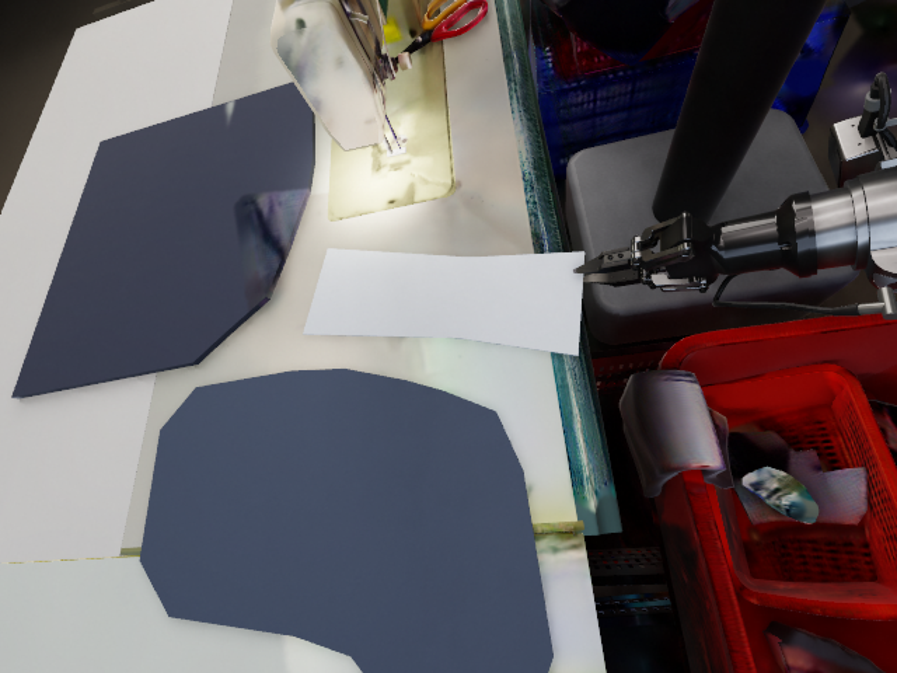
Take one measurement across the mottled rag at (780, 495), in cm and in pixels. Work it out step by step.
True size ≈ 5.4 cm
Opposite edges: (772, 507), (793, 477)
Apparent size = √((793 - 772)² + (507 - 477)²) = 37 px
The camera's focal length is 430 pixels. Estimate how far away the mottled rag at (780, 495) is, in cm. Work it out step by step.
Depth = focal length × true size / apparent size = 430 × 5.4 / 37 = 62.8 cm
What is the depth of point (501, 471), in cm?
41.7
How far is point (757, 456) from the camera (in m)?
0.666
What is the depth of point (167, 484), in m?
0.501
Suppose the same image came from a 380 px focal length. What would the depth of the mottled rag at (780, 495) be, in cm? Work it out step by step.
Depth = focal length × true size / apparent size = 380 × 5.4 / 37 = 55.5 cm
